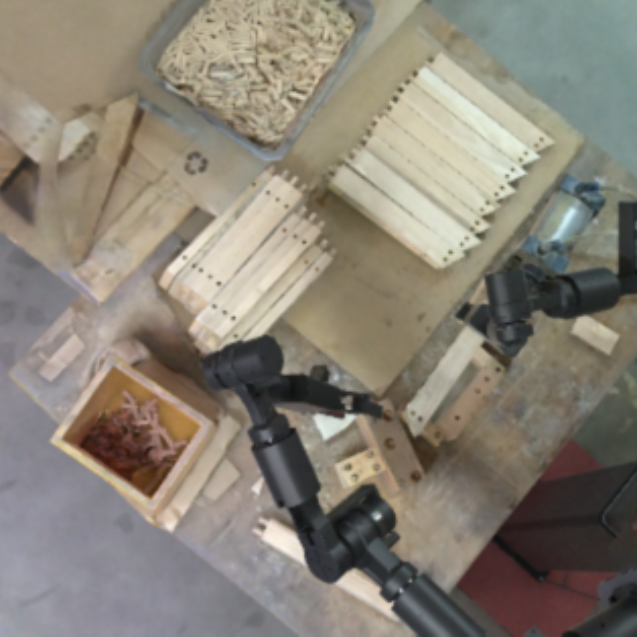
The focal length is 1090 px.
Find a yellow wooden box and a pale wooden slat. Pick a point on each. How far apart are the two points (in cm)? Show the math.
Yellow wooden box: pixel (94, 406), depth ≈ 187.7 cm
Pale wooden slat: pixel (425, 408), depth ≈ 192.7 cm
Difference across the image ≈ 57.2 cm
Depth difference = 192.7 - 187.7 = 5.0 cm
Total distance = √(difference across the image² + depth difference²) = √(57.2² + 5.0²) = 57.4 cm
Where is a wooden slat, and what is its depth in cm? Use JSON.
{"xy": [475, 226], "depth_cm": 210.9}
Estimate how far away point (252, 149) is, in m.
1.974
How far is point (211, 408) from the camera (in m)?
1.989
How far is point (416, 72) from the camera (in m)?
2.175
